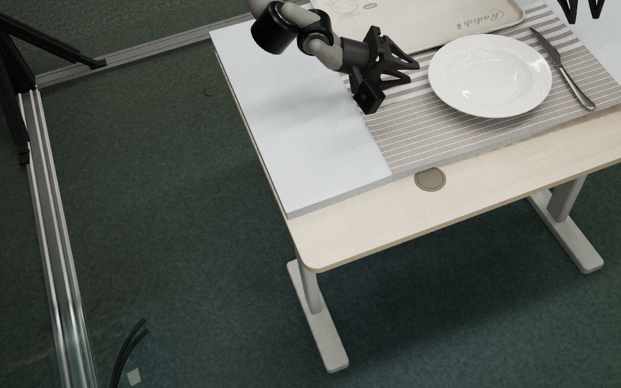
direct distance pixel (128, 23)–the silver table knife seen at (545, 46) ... 6 ft
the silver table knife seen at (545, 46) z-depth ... 4 ft
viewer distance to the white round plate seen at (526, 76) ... 3 ft
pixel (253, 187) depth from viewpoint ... 6 ft
